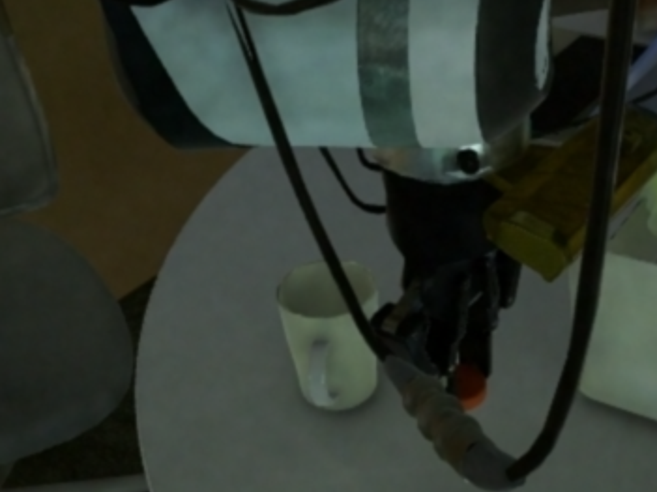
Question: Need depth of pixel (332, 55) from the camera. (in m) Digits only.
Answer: 0.39

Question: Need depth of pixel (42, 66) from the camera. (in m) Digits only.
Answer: 1.96

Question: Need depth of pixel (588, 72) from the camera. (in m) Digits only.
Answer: 1.33

